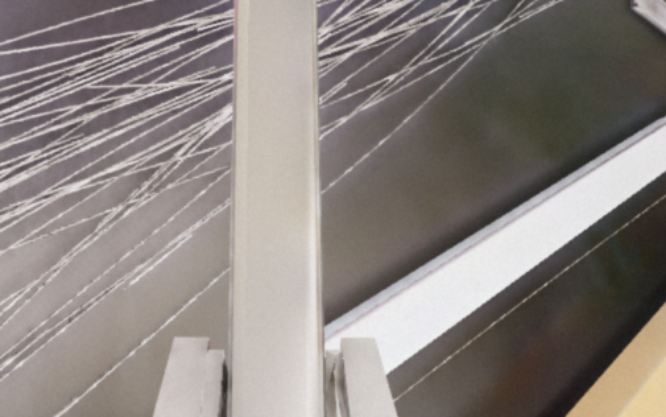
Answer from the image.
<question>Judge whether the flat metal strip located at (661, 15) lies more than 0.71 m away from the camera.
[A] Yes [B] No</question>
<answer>[B]</answer>
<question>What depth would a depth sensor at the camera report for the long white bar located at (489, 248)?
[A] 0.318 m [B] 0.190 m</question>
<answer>[A]</answer>
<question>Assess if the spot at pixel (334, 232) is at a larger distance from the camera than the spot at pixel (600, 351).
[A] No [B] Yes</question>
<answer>[A]</answer>
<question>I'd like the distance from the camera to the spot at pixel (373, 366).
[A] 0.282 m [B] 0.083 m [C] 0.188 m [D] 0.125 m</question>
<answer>[B]</answer>
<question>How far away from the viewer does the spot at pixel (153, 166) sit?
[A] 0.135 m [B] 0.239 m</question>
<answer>[B]</answer>
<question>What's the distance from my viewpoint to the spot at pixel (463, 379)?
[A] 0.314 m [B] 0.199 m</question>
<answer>[A]</answer>
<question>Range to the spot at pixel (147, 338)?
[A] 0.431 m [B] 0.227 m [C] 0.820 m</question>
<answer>[B]</answer>
